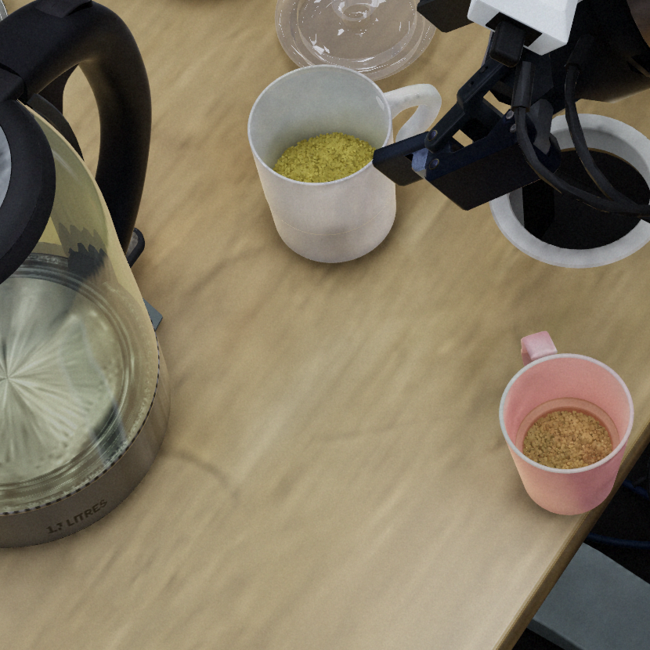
Q: the depth at the yellow granules at [326, 152] in m? Use a full sentence.
A: In this image, the depth of the yellow granules at [326, 152] is roughly 1.34 meters.
Q: So how far away from us is the white mug at [302, 113] in this picture in m? Use a full sentence.
A: From the viewpoint of this photo, the white mug at [302, 113] is 1.33 meters away.
Q: What is the distance between the camera and the surface at [216, 14] in m? Use a full sentence.
A: In camera coordinates, the surface at [216, 14] has a depth of 1.42 meters.
Q: How far from the camera would you say the surface at [1, 539] is in m? Use a full sentence.
A: Looking through the camera, the surface at [1, 539] is about 1.26 meters away.
